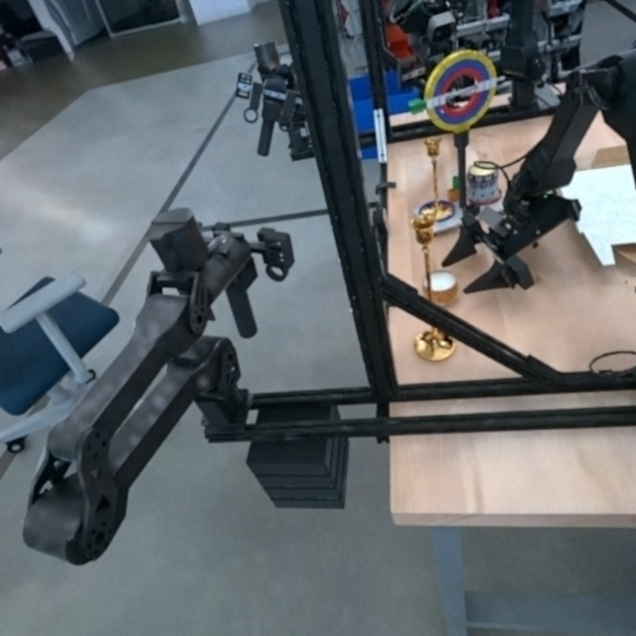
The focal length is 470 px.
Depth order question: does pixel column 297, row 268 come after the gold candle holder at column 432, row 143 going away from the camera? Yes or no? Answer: Yes.
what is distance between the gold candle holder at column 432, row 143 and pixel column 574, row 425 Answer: 0.565 m.
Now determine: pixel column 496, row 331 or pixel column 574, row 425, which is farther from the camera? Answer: Pixel column 496, row 331.
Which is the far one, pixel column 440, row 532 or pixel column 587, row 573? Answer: Pixel column 587, row 573.
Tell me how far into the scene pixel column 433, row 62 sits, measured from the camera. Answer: 0.886 m.
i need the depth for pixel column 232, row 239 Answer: 0.668 m.
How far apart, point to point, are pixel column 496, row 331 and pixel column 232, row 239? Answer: 0.437 m.
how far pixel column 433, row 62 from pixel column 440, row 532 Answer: 0.816 m.
